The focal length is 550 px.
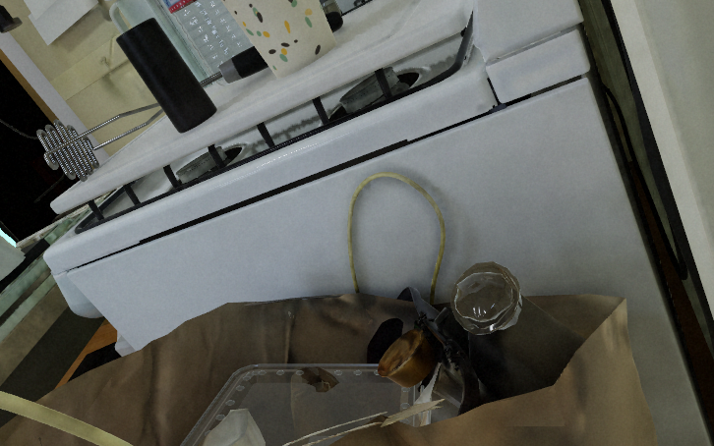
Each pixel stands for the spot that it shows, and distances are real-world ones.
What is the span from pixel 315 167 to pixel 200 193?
117 millimetres

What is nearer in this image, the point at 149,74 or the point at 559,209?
the point at 559,209

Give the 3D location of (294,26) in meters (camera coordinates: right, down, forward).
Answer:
(-0.051, -0.160, 0.446)

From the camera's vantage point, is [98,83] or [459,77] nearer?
[459,77]

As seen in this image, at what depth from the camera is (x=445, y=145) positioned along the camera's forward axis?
392 millimetres

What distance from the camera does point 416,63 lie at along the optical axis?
1.889ft

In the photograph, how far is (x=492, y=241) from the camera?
427 mm

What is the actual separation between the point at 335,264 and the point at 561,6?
269 mm

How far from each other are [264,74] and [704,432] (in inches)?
20.98

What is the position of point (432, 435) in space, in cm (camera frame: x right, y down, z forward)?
(3.2, 9.1, 23.4)

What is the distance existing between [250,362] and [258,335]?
0.02 meters

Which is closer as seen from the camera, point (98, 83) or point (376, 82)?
point (376, 82)

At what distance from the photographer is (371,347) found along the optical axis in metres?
0.50

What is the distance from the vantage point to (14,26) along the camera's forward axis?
0.96 meters

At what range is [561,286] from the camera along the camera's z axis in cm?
43.5

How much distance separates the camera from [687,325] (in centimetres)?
121.3

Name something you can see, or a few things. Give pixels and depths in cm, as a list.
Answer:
- potato masher (72, 140): 51.1 cm
- orange-brown short cylinder (404, 370): 41.6 cm
- clear round container (485, 292): 31.4 cm

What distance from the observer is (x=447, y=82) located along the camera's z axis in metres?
0.38
